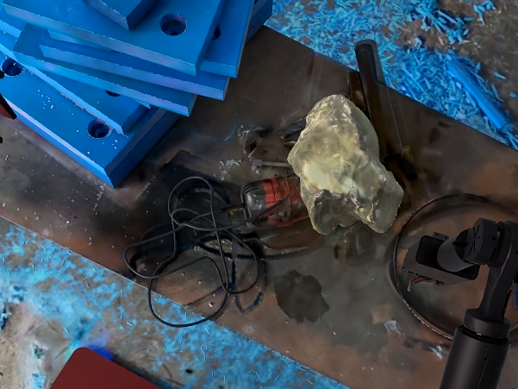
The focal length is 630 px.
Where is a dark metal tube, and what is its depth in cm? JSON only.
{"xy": [368, 59], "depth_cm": 128.0}
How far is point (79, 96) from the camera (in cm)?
109.5
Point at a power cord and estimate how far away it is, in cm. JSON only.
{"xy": [229, 227], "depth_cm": 113.0}
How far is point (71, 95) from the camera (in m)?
1.109
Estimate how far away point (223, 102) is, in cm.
126.8
